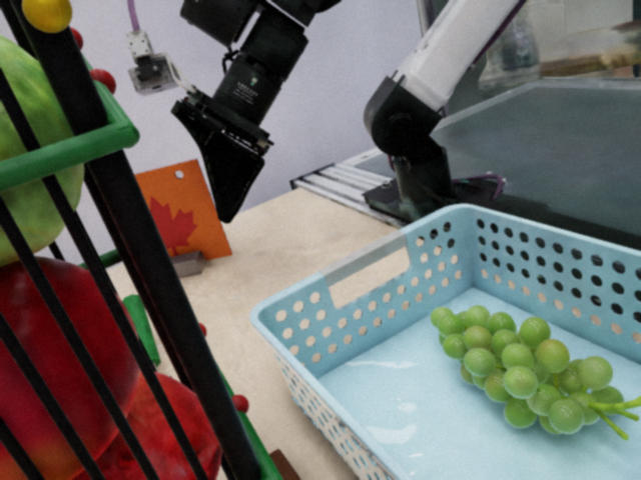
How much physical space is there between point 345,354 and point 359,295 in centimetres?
10.4

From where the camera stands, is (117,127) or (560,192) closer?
(117,127)

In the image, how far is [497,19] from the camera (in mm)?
521

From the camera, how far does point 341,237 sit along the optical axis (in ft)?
2.085

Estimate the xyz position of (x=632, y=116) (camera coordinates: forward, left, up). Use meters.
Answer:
(0.739, -0.447, 0.177)

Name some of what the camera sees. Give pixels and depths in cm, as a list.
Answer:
- green fake grapes (509, 376): 28.9 cm
- black barred tower (124, 208): 12.6 cm

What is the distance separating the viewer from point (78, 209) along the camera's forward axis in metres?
0.730

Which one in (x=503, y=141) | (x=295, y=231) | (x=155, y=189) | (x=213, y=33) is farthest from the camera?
(x=503, y=141)

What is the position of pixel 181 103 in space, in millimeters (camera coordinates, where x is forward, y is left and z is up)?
(495, 133, 131)

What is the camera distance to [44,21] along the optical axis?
8.9 cm

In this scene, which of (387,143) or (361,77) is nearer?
(387,143)

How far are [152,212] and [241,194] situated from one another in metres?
0.161

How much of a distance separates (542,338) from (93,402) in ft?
0.844

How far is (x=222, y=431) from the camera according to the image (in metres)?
0.157

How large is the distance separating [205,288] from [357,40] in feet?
1.649

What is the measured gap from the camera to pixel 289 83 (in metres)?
0.823

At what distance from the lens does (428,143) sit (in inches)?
21.79

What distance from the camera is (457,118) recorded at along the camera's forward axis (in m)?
0.955
